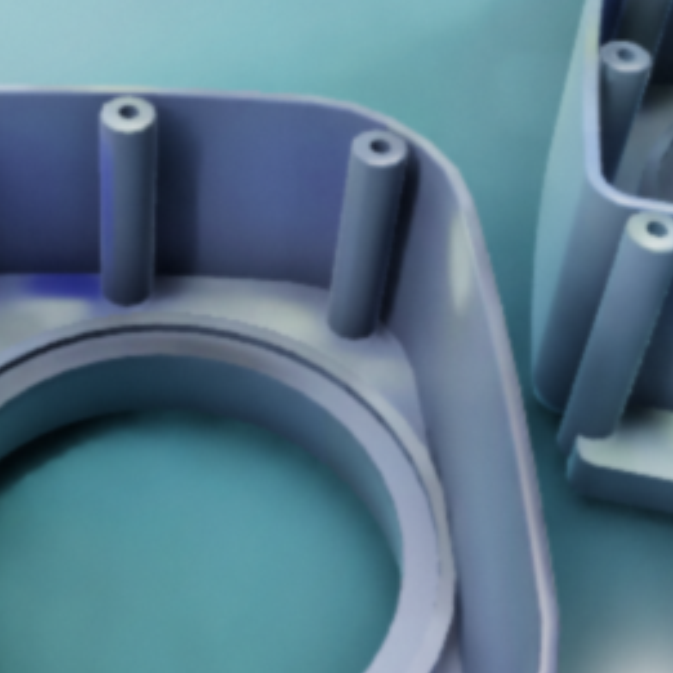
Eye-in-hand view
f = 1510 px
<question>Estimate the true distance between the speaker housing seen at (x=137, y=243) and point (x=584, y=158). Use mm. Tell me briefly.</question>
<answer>Just about 48 millimeters.</answer>
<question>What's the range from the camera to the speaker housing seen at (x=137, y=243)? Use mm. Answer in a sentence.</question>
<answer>The speaker housing seen at (x=137, y=243) sits about 163 millimeters away.</answer>
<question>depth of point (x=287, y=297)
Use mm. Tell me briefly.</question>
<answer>Depth: 174 millimeters.</answer>
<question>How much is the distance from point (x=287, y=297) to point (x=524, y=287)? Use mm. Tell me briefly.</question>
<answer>Around 35 millimeters, point to point.</answer>
